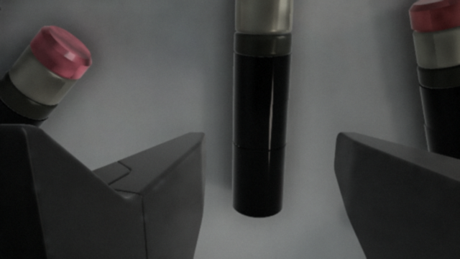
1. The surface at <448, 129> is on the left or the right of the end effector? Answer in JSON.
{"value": "right"}
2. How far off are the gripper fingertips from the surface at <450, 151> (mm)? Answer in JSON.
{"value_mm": 68}
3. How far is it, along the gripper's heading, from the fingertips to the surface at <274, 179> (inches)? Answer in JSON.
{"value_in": 1.0}
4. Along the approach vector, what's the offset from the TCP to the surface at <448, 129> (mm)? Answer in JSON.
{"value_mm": 25}
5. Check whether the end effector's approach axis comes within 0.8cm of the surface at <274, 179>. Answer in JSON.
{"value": false}
